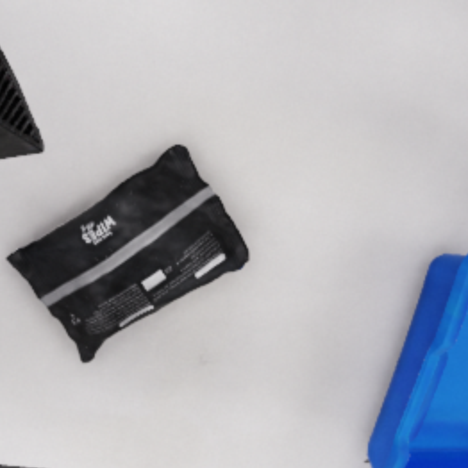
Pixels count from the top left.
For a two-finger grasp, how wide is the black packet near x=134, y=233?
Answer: 7.8 cm
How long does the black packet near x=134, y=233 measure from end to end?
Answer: 13.4 cm
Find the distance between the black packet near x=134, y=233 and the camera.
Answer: 31.6 cm
